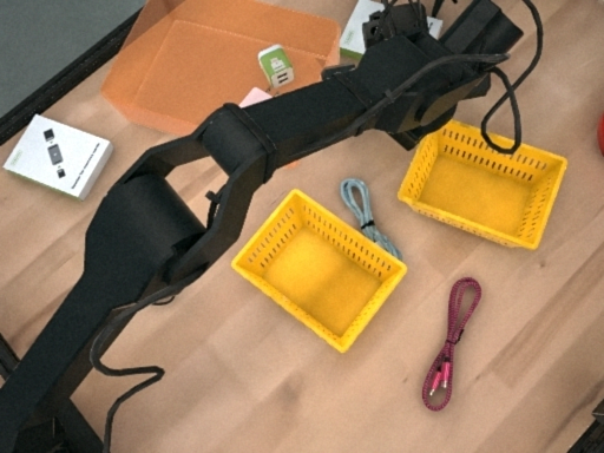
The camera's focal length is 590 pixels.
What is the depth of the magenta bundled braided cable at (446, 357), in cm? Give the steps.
Physical size ≈ 15.0 cm
Opposite edges: (430, 410), (471, 277)
Size in pixels = sqrt((471 - 430)^2 + (410 - 277)^2) = 139 px
Depth = focal length * physical size / size in pixels = 590 * 15.0 / 139 = 63.7 cm
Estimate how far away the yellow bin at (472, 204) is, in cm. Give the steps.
Physical size ≈ 15.3 cm
Opposite edges: (413, 158), (551, 207)
Size in pixels = sqrt((551 - 413)^2 + (207 - 158)^2) = 146 px
Depth = focal length * physical size / size in pixels = 590 * 15.3 / 146 = 61.8 cm
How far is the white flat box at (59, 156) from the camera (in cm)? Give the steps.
Physical size ≈ 11.8 cm
Opposite edges: (18, 140), (100, 173)
Size in pixels = sqrt((100 - 18)^2 + (173 - 140)^2) = 88 px
Depth = focal length * physical size / size in pixels = 590 * 11.8 / 88 = 79.1 cm
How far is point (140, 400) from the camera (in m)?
0.64
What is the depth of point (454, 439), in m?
0.60
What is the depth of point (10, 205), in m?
0.74
